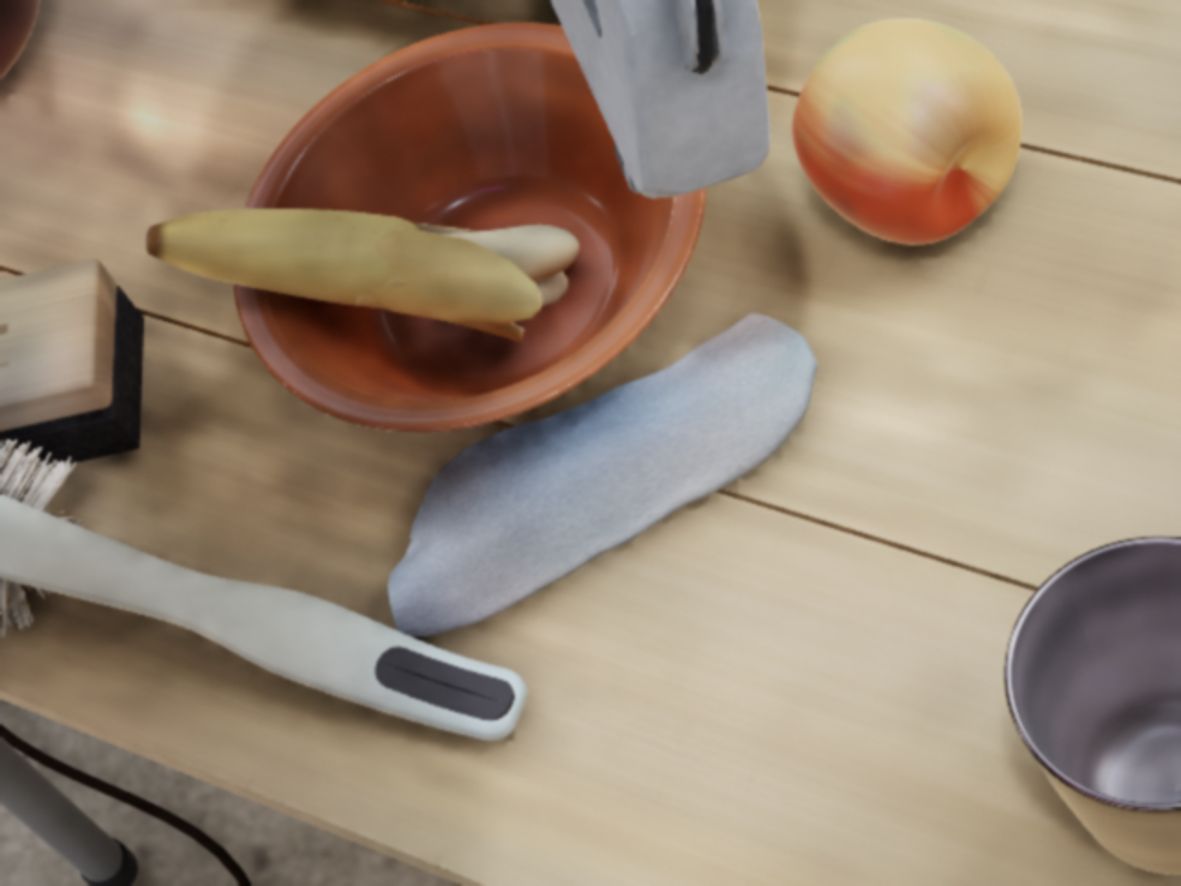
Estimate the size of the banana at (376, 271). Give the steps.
Physical size: about 14.0 cm
Edges: (151, 255), (567, 285)
Size in pixels = sqrt((567 - 151)^2 + (285 - 255)^2) = 417 px
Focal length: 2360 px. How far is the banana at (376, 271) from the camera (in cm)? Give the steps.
Depth = focal length * physical size / size in pixels = 2360 * 14.0 / 417 = 79.2 cm
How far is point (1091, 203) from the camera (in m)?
0.772
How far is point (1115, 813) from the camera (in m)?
0.587
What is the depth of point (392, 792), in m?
0.732
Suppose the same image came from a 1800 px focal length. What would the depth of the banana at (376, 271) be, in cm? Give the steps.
Depth = focal length * physical size / size in pixels = 1800 * 14.0 / 417 = 60.4 cm
